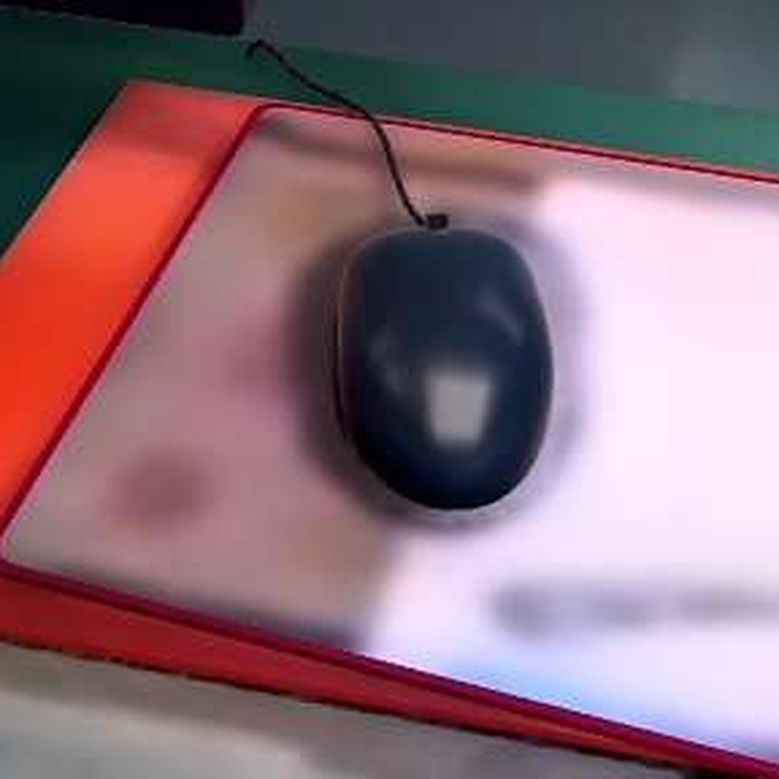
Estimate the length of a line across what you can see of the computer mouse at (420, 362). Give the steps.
Actual size ≈ 6.0 cm
Edges: (338, 362), (553, 362)
Apparent size = 553 - 338 = 215 px
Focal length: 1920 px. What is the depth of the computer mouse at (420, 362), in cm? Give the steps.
Distance from the camera = focal length · actual size / apparent size = 1920 · 6.0 / 215 = 53.6 cm
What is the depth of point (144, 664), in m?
0.482
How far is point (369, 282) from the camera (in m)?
0.542
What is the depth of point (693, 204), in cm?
63.2
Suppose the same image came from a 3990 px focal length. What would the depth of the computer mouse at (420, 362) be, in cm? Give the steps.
Distance from the camera = focal length · actual size / apparent size = 3990 · 6.0 / 215 = 111.3 cm
